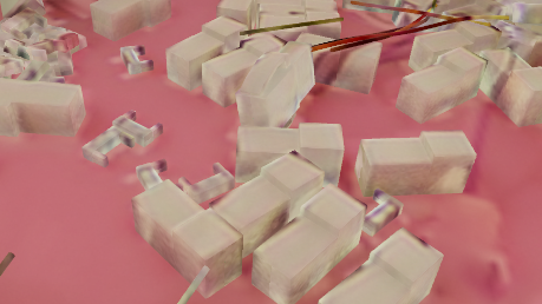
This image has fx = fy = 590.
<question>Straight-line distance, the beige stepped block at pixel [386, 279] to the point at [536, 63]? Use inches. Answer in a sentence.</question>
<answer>In the real scene, the beige stepped block at pixel [386, 279] and the point at [536, 63] are separated by 4.1 inches, point to point.</answer>
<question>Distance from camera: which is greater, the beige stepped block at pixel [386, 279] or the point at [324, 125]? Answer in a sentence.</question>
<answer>Given the beige stepped block at pixel [386, 279] and the point at [324, 125], the farther one from the lens is the point at [324, 125].</answer>
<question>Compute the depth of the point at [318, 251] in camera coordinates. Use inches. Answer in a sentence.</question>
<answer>The scene depth at the point at [318, 251] is 4.4 inches.</answer>
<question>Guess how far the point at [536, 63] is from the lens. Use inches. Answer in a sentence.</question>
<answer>The scene depth at the point at [536, 63] is 7.1 inches.</answer>
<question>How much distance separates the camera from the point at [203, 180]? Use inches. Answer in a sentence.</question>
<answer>Seen from the camera, the point at [203, 180] lies at a depth of 5.4 inches.</answer>
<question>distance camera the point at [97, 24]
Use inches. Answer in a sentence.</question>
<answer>The point at [97, 24] is at a depth of 7.4 inches.</answer>
